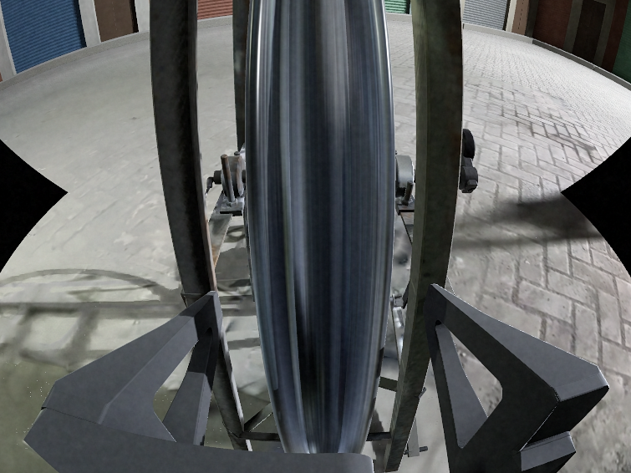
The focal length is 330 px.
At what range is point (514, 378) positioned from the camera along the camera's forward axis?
0.209ft

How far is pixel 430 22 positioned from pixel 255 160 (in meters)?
0.16

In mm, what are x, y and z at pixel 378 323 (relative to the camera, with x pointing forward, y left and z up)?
(97, -19, -27)

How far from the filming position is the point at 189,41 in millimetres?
176

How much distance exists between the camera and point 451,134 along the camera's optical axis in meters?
0.20

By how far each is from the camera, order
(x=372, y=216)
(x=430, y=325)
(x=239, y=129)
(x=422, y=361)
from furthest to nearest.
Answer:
1. (x=239, y=129)
2. (x=422, y=361)
3. (x=430, y=325)
4. (x=372, y=216)

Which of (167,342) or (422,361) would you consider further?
(422,361)

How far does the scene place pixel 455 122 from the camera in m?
0.20

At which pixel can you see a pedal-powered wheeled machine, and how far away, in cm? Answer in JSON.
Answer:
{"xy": [306, 58], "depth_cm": 8.9}

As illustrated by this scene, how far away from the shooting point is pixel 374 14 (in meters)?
0.08

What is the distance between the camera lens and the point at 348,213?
96 mm

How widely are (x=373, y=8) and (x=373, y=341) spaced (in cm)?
10.2

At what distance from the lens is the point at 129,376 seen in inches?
2.44

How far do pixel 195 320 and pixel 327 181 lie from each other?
60 millimetres

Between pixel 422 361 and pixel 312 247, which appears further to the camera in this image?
pixel 422 361

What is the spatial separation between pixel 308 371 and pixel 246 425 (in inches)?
17.05

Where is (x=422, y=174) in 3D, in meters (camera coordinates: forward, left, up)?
(0.226, -0.077, 0.045)

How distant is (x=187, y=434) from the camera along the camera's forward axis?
0.303 feet
